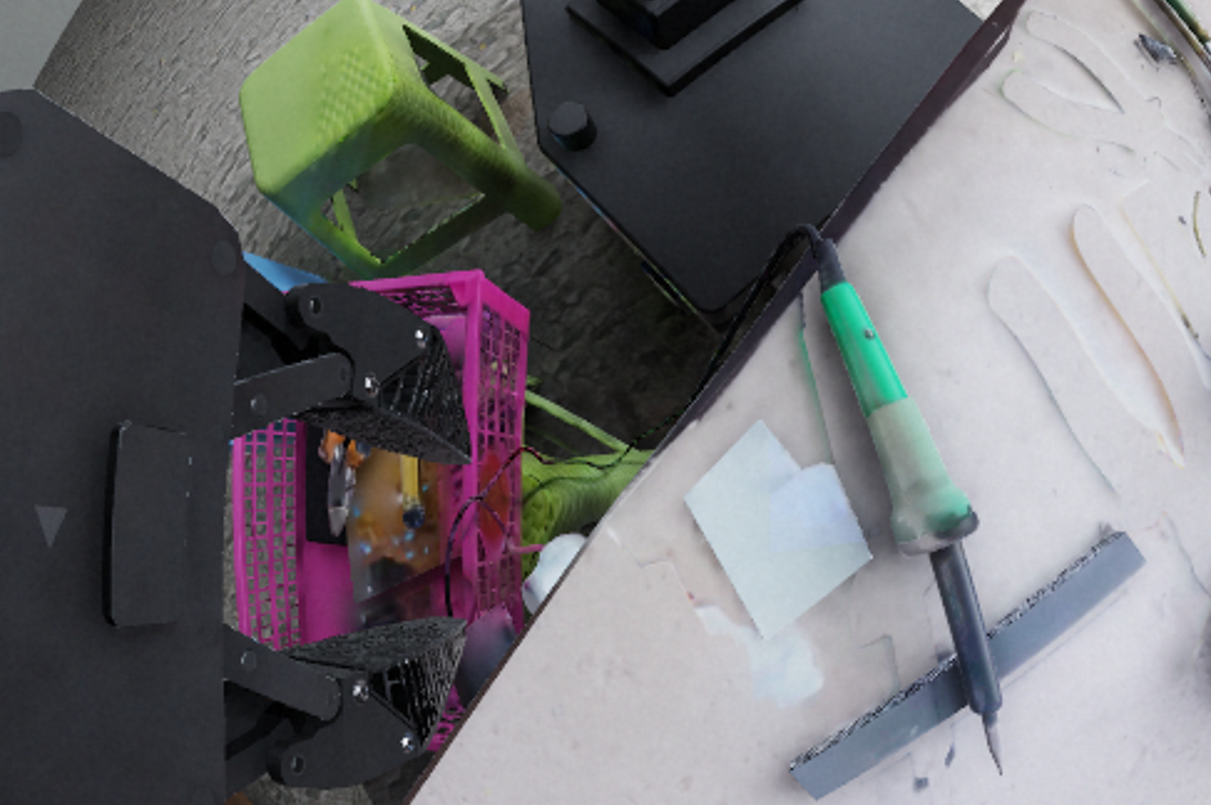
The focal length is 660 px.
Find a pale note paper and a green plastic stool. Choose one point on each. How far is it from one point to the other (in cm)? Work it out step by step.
Pale note paper: at (804, 542), depth ≈ 25.6 cm
Green plastic stool: at (326, 73), depth ≈ 66.3 cm
Offset across the image ≈ 77.1 cm
Depth offset = 66.3 − 25.6 = 40.7 cm
Total distance = √(offset across the image² + depth offset²) = √(77.1² + 40.7²) = 87.2 cm
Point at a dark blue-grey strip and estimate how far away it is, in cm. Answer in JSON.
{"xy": [911, 704], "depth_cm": 24.3}
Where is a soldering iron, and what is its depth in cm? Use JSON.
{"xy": [893, 426], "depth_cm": 22.7}
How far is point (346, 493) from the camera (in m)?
0.601
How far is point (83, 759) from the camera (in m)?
0.043
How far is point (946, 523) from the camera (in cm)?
21.8
